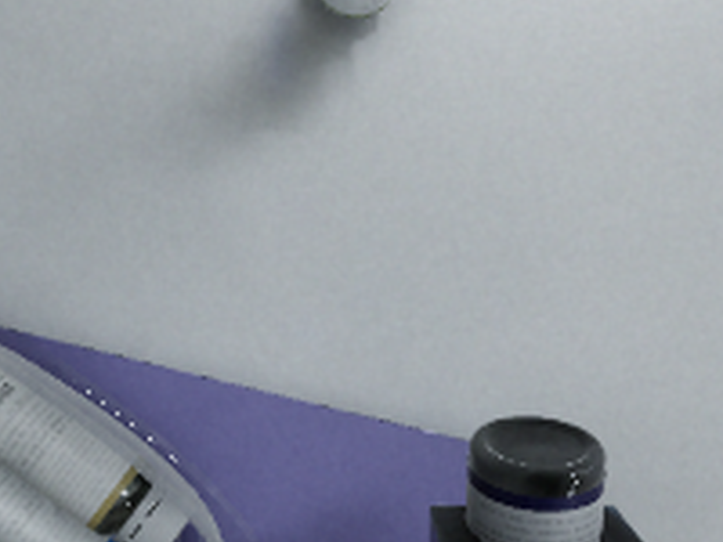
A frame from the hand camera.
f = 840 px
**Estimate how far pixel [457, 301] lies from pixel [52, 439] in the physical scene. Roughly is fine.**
5 inches

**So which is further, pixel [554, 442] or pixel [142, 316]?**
pixel [142, 316]

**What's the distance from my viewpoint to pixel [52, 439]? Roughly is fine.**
9 inches

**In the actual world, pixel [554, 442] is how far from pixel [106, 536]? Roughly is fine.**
6 inches

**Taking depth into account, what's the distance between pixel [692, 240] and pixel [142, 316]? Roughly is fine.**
6 inches

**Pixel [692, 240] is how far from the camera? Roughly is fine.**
10 inches

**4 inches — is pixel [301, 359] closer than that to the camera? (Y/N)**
N

